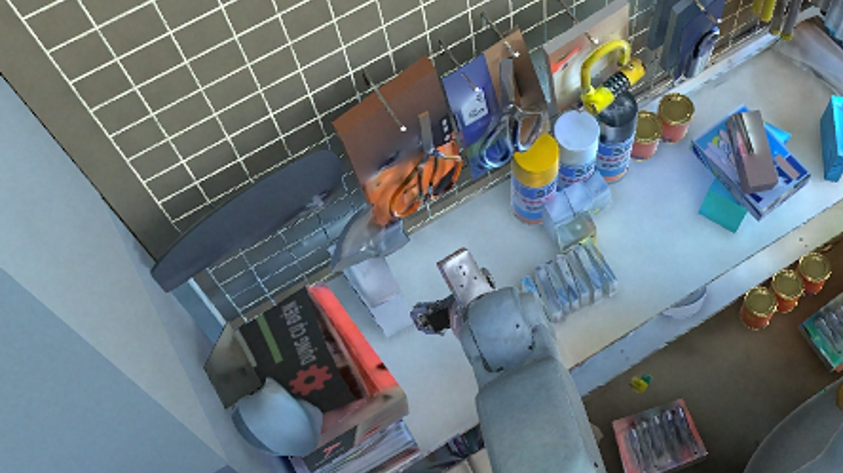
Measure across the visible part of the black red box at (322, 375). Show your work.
Actual size ≈ 20.0 cm
Edge pixels: (279, 303), (362, 441)
Apparent size = √((362 − 279)² + (441 − 303)²) = 161 px
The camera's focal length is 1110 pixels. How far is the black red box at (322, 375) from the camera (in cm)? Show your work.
Depth = focal length × actual size / apparent size = 1110 × 20.0 / 161 = 137.9 cm
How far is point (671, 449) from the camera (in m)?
1.855
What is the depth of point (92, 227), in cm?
105.1
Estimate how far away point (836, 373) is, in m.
1.942
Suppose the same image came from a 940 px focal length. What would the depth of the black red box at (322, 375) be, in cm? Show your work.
Depth = focal length × actual size / apparent size = 940 × 20.0 / 161 = 116.8 cm
